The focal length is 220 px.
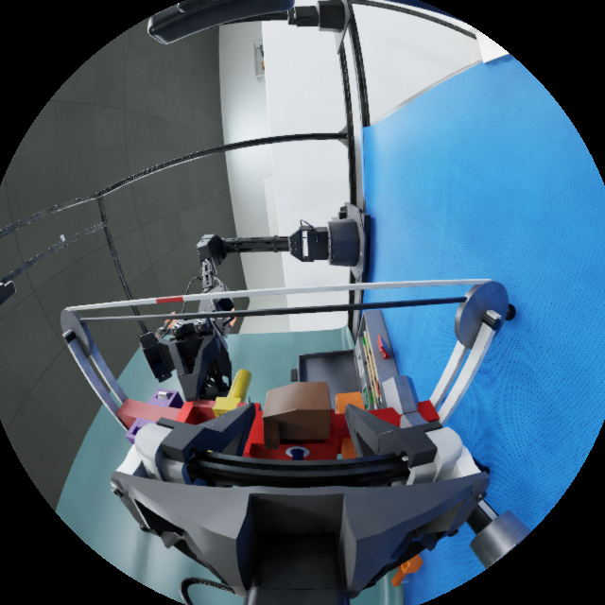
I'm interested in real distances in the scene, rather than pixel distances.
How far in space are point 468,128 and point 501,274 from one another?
0.479 ft

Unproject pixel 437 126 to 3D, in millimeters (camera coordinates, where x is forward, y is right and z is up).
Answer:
(172, 160, 210)

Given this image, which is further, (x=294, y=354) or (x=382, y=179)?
(x=294, y=354)

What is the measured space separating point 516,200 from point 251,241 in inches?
23.59

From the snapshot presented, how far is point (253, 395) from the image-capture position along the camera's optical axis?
0.660m

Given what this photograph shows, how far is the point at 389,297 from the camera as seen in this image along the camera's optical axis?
441 mm

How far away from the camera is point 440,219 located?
225 millimetres

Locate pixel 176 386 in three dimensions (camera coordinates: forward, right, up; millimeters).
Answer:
(687, -461, -305)

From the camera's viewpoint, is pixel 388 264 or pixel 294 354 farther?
pixel 294 354

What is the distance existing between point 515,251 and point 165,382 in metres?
0.963

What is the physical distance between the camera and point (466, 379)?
0.426 ft

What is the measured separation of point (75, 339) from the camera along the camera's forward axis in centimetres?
13.4

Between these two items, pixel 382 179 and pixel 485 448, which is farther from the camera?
pixel 382 179

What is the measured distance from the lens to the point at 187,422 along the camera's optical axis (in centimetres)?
16.7

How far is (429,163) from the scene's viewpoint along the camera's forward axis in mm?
216

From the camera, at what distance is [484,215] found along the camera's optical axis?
146 millimetres

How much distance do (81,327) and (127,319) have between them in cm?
7.3
